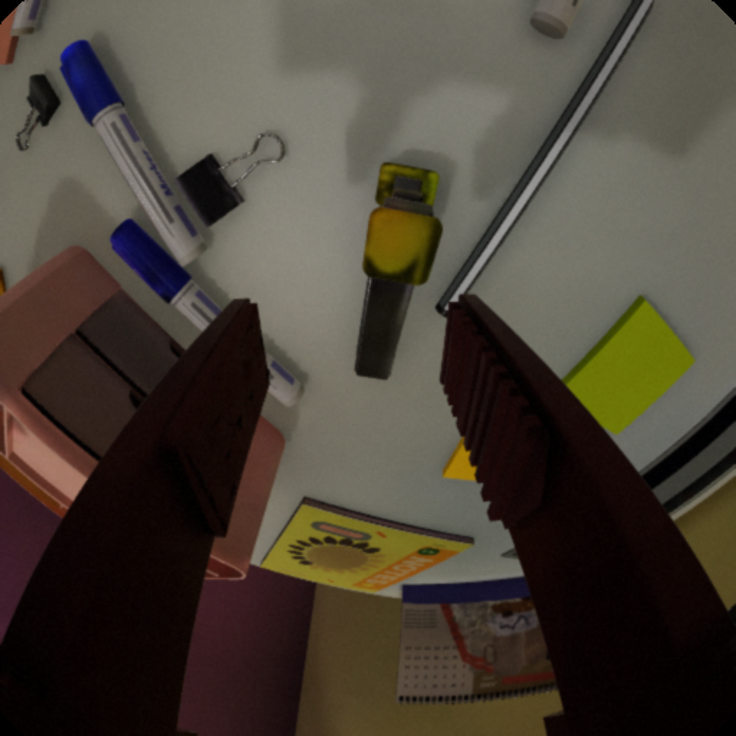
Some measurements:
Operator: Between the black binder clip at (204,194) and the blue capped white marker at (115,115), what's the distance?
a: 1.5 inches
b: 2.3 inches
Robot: b
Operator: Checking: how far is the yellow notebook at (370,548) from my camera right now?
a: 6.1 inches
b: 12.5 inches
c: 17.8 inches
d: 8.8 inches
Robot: b
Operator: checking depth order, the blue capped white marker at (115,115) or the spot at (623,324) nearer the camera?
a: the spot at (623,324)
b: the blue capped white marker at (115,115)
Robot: b
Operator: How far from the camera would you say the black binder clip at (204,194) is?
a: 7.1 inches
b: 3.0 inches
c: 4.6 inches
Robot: c
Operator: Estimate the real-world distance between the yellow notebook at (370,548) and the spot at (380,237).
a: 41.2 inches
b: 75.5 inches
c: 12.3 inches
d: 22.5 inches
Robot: c
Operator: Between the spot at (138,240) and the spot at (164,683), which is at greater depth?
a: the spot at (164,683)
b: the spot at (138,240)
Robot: b
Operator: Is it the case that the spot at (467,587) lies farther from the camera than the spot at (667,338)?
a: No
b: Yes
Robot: b
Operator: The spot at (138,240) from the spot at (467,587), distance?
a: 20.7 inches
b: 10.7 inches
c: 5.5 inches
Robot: a
